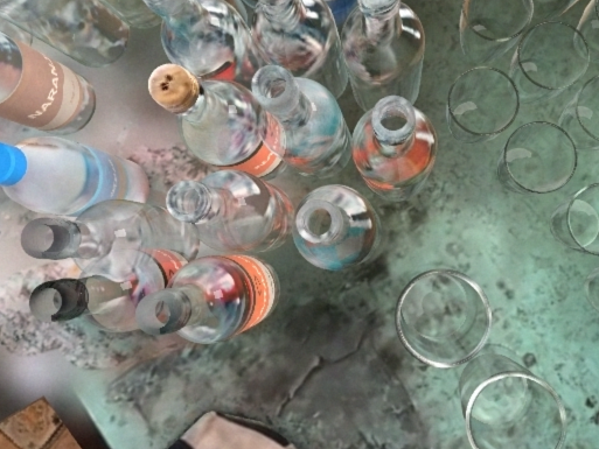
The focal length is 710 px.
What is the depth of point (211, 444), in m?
0.66
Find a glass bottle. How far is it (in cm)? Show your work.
Location: (355, 232)
Edges: (296, 247), (373, 208)
Apparent size = sqrt((373 - 296)^2 + (247 - 208)^2) = 86 px
Real size ≈ 6.5 cm
Distance = focal length * real size / apparent size = 710 * 6.5 / 86 = 53.7 cm
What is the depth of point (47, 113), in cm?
64.4
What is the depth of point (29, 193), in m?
0.52
